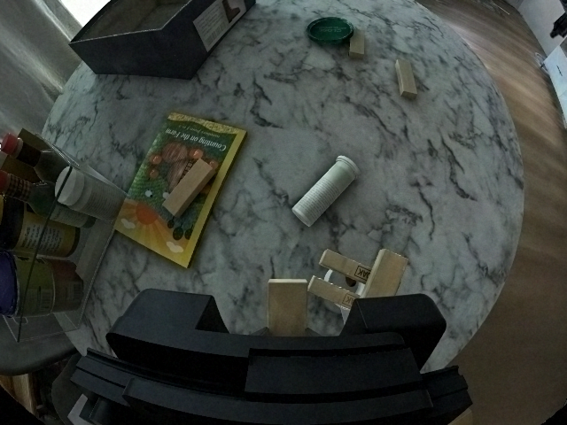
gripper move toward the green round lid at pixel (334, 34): 7.6 cm to the right, 28.1 cm up, 33.0 cm forward.
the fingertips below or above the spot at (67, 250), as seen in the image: Below.
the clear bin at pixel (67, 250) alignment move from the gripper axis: 27.0 cm to the left, 0.3 cm up.
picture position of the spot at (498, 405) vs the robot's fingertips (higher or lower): Lower.
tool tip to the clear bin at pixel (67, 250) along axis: 7.0 cm.
